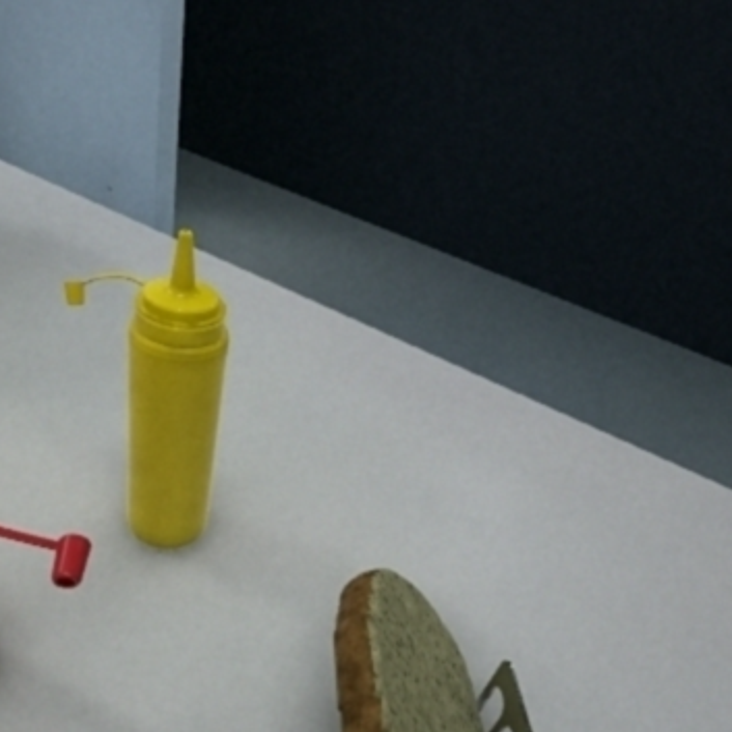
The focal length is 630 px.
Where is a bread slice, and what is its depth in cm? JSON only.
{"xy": [430, 714], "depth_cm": 25.4}
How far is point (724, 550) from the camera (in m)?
0.47
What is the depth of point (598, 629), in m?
0.39
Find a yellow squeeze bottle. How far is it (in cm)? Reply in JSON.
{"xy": [158, 378], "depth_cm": 29.4}
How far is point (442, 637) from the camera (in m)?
0.31
